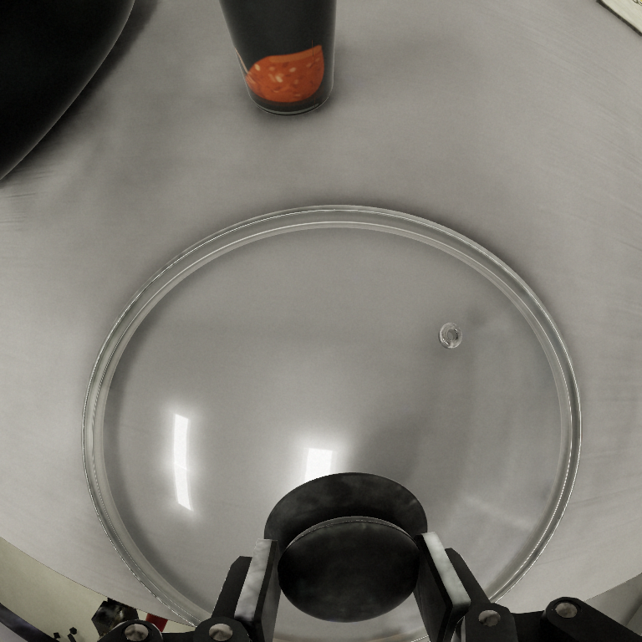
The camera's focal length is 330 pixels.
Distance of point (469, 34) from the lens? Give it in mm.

132 millimetres

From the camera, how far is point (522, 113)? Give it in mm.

133 millimetres

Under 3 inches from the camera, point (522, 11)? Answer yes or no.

No

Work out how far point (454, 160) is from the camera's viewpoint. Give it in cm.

13.3 centimetres

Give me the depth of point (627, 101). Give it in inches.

5.2 inches

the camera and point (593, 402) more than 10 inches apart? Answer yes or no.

No

